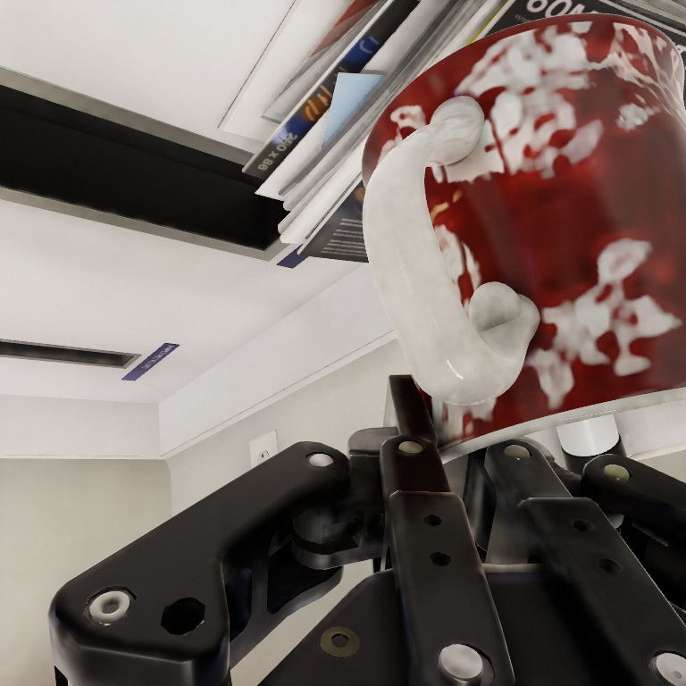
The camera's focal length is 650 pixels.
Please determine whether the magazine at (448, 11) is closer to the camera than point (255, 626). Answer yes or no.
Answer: No.
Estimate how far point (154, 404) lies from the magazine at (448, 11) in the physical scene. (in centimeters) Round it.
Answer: Around 101 cm.
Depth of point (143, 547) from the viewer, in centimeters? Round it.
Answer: Around 10 cm.
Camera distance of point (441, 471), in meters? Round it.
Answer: Around 0.12 m.
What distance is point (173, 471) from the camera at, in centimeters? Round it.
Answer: Around 122 cm.
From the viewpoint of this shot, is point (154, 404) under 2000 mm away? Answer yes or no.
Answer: Yes.
